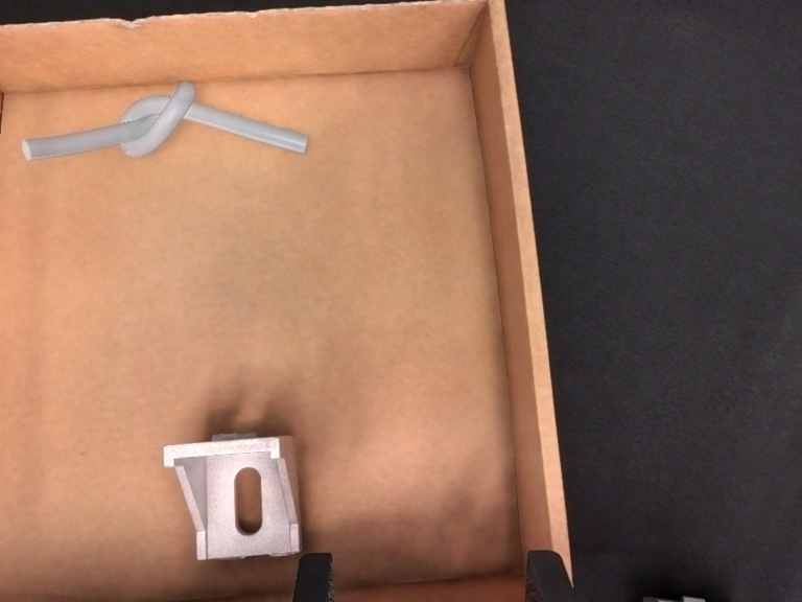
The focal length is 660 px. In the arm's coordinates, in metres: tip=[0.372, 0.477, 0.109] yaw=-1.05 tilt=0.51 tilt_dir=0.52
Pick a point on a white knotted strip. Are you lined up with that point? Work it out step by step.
White knotted strip: pixel (160, 117)
Where the gripper would land: (418, 545)
Error right in the picture ≈ -0.094 m
Error up in the picture ≈ 0.152 m
Picture right, in the arm's axes = (cos(yaw), sin(yaw)) = (cos(-1.05), sin(-1.05)) = (0.498, -0.867)
Picture up, in the arm's axes = (-sin(yaw), cos(yaw)) = (0.867, 0.498)
Move = error right * picture right + error up * picture up = -0.094 * (0.498, -0.867) + 0.152 * (0.867, 0.498) = (0.085, 0.157) m
Goal = tip + move = (0.372, 0.477) + (0.085, 0.157) = (0.457, 0.634) m
Distance to move = sqrt(0.085^2 + 0.157^2) = 0.179 m
Lined up (within 0.02 m)? 0.179 >= 0.02, so no
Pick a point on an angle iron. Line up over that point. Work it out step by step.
Angle iron: pixel (280, 528)
Where the gripper would land: (418, 545)
Error right in the picture ≈ -0.048 m
Error up in the picture ≈ 0.007 m
Picture right, in the arm's axes = (cos(yaw), sin(yaw)) = (cos(-1.05), sin(-1.05)) = (0.498, -0.867)
Picture up, in the arm's axes = (-sin(yaw), cos(yaw)) = (0.867, 0.498)
Move = error right * picture right + error up * picture up = -0.048 * (0.498, -0.867) + 0.007 * (0.867, 0.498) = (-0.018, 0.045) m
Goal = tip + move = (0.372, 0.477) + (-0.018, 0.045) = (0.354, 0.522) m
Distance to move = sqrt((-0.018)^2 + 0.045^2) = 0.048 m
Lined up before moving (within 0.02 m)? 0.048 >= 0.02, so no
